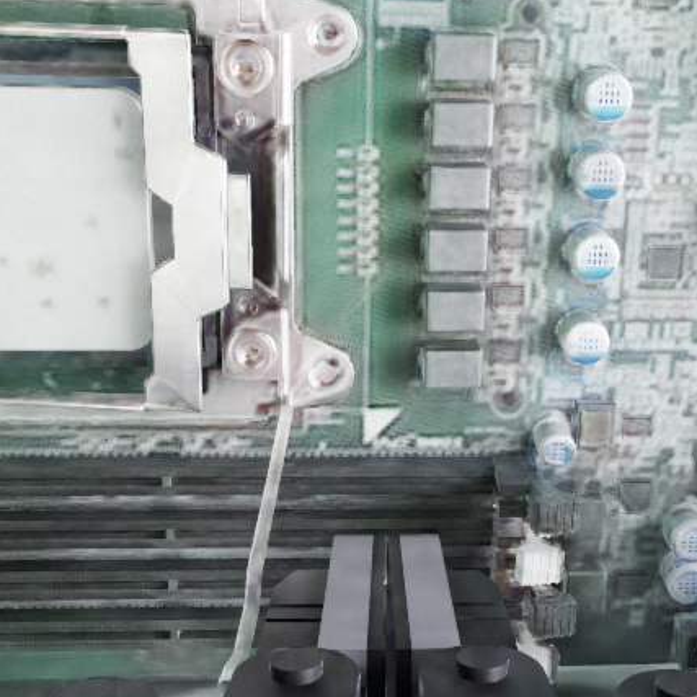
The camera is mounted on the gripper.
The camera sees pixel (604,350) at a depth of 204 millimeters.
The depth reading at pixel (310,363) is 210 millimeters.
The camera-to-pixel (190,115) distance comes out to 183 millimeters.
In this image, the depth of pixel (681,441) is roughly 217 millimeters.
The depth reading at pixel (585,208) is 204 millimeters.
